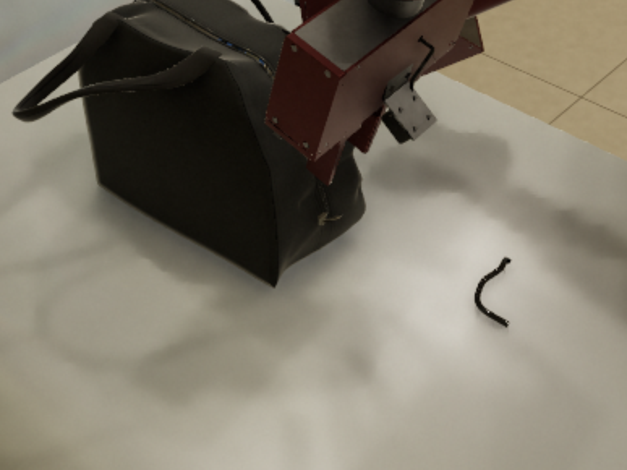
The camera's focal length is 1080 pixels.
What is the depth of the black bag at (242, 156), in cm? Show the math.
True size ≈ 26.3 cm
Edges: (96, 19), (333, 241)
Apparent size = √((333 - 96)² + (241 - 19)²) = 325 px
Depth = focal length × true size / apparent size = 1080 × 26.3 / 325 = 87.4 cm
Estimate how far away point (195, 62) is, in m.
0.810
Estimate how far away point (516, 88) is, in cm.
257.5
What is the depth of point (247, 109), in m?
0.793
